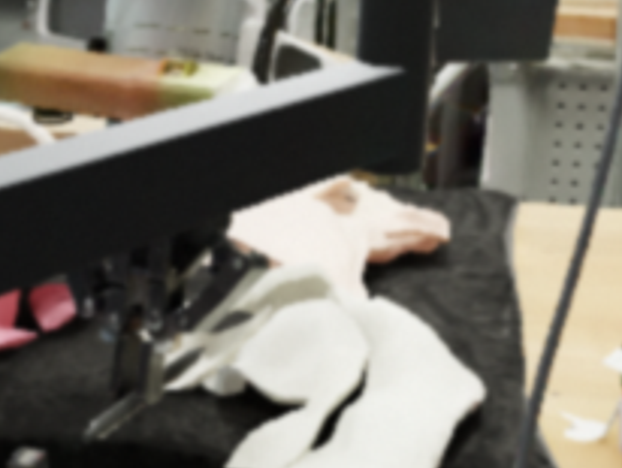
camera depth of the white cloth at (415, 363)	1043 millimeters
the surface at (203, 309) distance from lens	867 millimeters
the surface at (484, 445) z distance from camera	1009 millimeters
